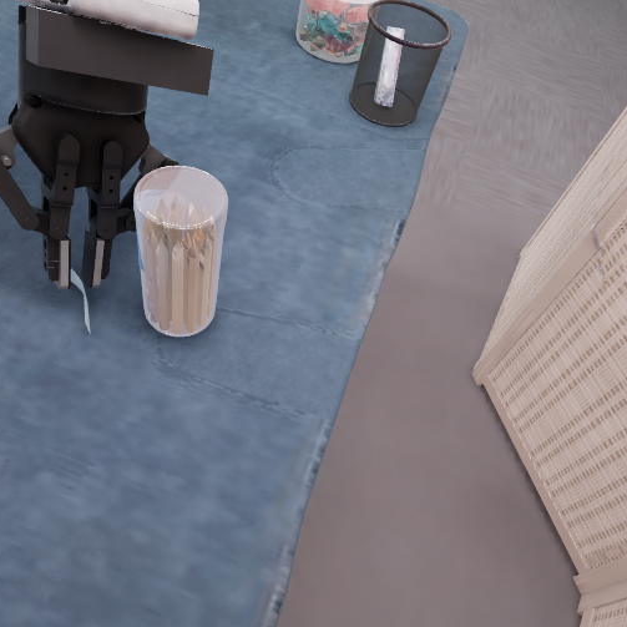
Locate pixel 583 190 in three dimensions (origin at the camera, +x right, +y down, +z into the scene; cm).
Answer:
(60.2, -27.3, 125.5)

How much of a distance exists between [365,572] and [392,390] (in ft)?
1.326

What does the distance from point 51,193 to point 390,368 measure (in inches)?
41.76

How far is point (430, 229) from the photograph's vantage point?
1664 millimetres

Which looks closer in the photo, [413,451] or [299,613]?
[299,613]

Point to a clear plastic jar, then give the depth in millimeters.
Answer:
(320, 35), 672 millimeters

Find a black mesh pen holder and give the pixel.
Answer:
[389,72]

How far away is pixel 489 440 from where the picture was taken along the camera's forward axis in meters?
1.284

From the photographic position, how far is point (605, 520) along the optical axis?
3.394 feet

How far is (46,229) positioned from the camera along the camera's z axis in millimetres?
385

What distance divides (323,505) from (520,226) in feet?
3.584

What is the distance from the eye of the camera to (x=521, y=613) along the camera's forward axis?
1074mm

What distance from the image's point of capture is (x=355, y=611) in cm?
102.6

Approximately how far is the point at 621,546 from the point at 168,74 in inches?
42.70

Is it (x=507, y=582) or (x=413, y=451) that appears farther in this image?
(x=413, y=451)

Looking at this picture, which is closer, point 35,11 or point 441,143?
point 35,11

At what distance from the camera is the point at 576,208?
4.015 ft

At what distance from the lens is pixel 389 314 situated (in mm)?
1448

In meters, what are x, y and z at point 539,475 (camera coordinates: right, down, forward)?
(0.479, 0.343, 1.192)
